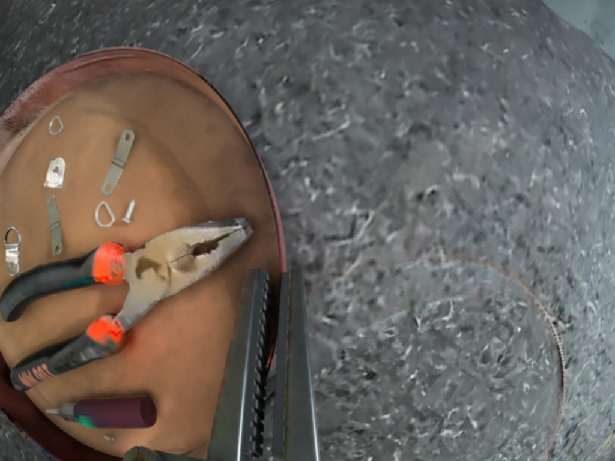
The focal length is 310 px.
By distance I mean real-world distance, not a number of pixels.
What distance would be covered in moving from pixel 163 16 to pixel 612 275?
1.215ft

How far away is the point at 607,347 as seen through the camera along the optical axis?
0.478ft

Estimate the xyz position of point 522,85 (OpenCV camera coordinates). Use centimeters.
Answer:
(14.9, -10.0, 16.6)

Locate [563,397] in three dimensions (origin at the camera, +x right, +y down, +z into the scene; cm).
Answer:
(17.3, 11.2, 14.1)

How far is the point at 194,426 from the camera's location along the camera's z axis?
0.135m

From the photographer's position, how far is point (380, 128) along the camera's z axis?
0.157 meters

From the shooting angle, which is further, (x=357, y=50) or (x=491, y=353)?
(x=357, y=50)

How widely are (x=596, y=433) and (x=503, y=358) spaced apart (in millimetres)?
152

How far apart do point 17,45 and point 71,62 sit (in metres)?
0.170

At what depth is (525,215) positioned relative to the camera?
15.4cm

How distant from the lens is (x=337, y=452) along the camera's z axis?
139 millimetres

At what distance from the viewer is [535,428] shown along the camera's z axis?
5.48 inches

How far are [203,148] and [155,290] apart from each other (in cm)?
7.0

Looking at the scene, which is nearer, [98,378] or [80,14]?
[98,378]

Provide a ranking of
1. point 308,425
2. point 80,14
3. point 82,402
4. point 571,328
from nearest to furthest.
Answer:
point 308,425 < point 82,402 < point 571,328 < point 80,14

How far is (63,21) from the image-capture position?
0.545 ft

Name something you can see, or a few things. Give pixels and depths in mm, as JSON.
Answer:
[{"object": "metal hanger", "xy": [51, 177], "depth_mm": 138}, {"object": "metal strap", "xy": [53, 228], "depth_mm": 136}]

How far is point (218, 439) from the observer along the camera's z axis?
0.069m
